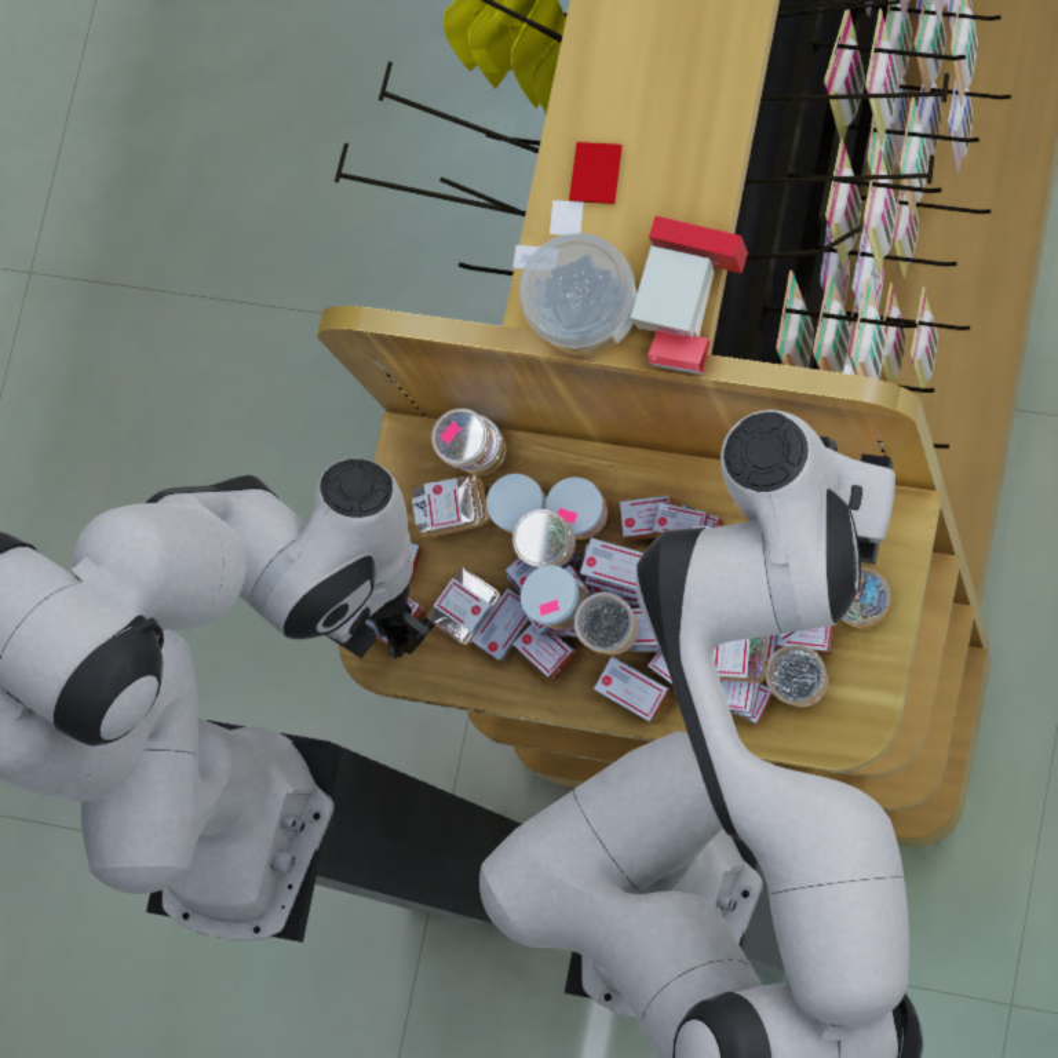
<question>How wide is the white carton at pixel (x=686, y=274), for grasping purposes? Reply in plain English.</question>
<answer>The estimated width of the white carton at pixel (x=686, y=274) is 0.2 feet.</answer>
